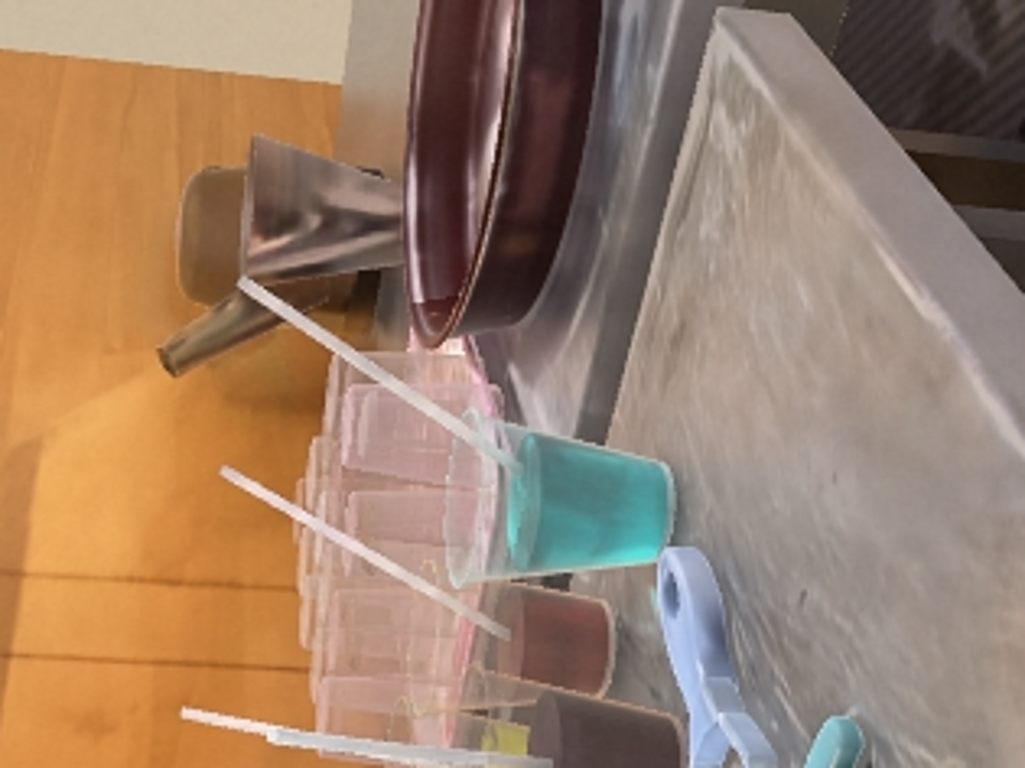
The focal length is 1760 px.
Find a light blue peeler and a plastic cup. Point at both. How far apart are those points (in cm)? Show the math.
Light blue peeler: at (684, 610), depth ≈ 65.4 cm
Plastic cup: at (610, 496), depth ≈ 71.0 cm
Difference across the image ≈ 4.9 cm
Depth difference = 71.0 - 65.4 = 5.6 cm
Distance = √(difference across the image² + depth difference²) = √(4.9² + 5.6²) = 7.4 cm
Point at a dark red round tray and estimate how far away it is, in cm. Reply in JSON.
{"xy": [479, 14], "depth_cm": 114.0}
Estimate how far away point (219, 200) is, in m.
1.57
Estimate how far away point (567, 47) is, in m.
0.88
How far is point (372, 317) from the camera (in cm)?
161.1
